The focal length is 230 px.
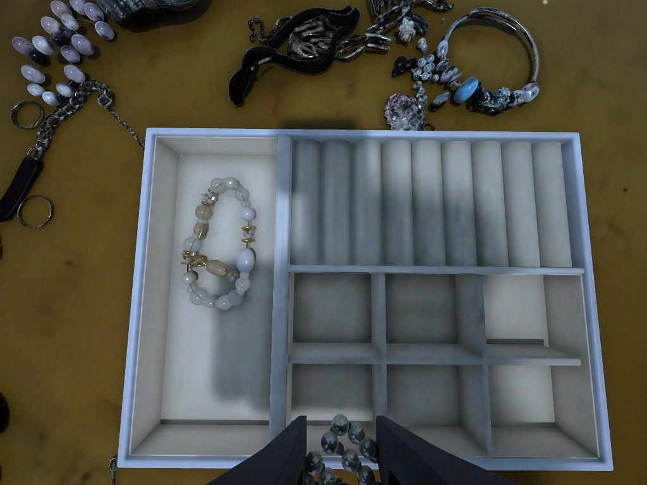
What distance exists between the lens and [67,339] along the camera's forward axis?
0.127 metres

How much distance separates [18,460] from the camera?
0.121 metres

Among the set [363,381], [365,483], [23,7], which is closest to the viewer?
[365,483]

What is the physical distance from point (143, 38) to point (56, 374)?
0.205 metres

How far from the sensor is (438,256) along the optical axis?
0.110m

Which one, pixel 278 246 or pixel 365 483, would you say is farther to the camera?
pixel 278 246

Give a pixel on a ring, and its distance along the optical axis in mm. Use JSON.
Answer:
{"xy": [40, 117], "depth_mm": 137}

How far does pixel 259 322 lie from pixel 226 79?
5.83 inches

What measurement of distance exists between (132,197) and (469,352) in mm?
202

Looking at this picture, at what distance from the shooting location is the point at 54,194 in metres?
0.135

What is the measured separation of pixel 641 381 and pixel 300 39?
0.906ft

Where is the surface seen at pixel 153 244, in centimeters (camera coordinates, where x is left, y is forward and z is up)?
(8.4, 11.4, -0.1)

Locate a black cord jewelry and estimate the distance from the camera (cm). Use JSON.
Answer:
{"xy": [311, 56], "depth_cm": 13.7}

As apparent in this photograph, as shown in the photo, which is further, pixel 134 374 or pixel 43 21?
pixel 43 21

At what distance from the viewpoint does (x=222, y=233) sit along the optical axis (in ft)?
0.424

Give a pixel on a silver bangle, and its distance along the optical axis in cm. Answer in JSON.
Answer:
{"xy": [489, 99], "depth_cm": 12.8}

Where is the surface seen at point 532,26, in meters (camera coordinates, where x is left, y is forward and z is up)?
(-0.134, 0.146, 0.139)

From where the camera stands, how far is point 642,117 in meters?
0.141

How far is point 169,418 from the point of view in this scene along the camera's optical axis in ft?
0.393

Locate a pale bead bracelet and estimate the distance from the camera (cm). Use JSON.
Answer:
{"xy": [201, 298], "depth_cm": 11.9}

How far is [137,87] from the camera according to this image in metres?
0.141
